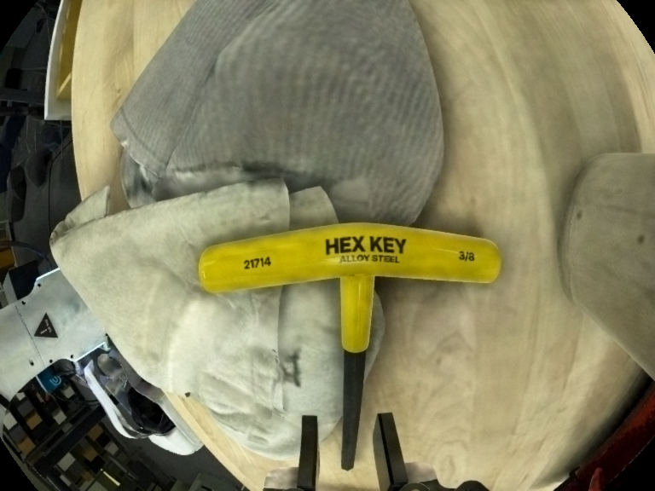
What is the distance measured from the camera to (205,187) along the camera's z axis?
0.321 feet

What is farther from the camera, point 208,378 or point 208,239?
point 208,378

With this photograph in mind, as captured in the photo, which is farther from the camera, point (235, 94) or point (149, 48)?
point (149, 48)

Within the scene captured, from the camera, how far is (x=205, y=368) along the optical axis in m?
0.14

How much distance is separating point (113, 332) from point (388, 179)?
0.19 m

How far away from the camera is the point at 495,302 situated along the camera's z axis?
0.390 ft

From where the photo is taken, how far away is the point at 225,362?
135mm

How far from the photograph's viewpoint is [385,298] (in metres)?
0.13

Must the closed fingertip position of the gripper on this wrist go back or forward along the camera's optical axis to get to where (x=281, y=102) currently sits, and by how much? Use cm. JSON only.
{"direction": "back", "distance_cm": 3.3}

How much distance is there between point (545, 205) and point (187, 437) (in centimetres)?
53.4

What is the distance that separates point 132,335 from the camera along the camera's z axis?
13.2 centimetres

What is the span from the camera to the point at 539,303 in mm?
114

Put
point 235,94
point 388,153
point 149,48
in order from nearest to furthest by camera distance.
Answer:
point 235,94, point 388,153, point 149,48

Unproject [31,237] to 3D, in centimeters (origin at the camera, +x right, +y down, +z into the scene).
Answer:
(-88.4, -2.4, 41.4)

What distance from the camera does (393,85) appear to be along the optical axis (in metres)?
0.08

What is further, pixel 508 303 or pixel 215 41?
pixel 508 303

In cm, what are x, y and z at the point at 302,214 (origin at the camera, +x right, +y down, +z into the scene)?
(-1.0, -1.2, 10.1)

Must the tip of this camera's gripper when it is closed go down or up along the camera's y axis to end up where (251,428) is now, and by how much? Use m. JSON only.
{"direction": "down", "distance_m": 0.039}

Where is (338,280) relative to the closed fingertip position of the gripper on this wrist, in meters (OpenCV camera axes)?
(-0.004, -0.069, 0.015)

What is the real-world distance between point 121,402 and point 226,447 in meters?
0.32

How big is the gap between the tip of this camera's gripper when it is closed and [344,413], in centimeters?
3.5

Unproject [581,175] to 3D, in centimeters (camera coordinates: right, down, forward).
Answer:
(13.5, -3.7, 8.8)

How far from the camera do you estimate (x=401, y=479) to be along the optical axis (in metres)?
0.06

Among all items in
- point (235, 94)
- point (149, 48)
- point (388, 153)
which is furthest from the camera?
point (149, 48)

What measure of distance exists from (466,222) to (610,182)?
8.0cm

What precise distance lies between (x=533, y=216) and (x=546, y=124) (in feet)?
0.16

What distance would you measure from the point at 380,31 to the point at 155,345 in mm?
209
